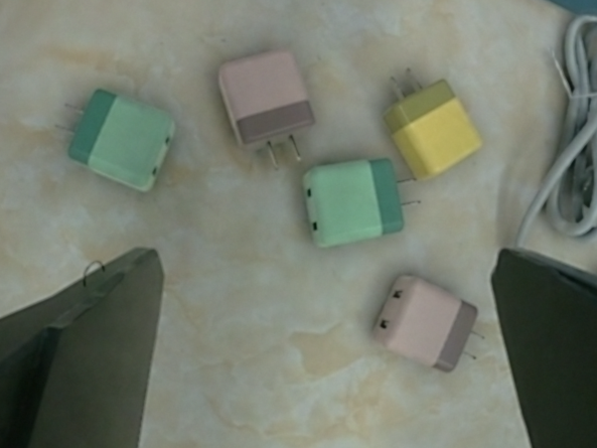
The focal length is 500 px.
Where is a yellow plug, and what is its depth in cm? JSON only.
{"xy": [429, 117], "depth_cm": 27.0}
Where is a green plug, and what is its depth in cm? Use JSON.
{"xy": [359, 195], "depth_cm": 25.6}
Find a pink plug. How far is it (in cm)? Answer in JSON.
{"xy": [272, 116], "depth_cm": 25.8}
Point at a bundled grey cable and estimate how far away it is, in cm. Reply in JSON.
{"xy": [589, 188], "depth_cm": 28.9}
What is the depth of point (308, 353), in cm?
26.5
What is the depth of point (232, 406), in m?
0.255
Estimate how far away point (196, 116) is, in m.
0.280
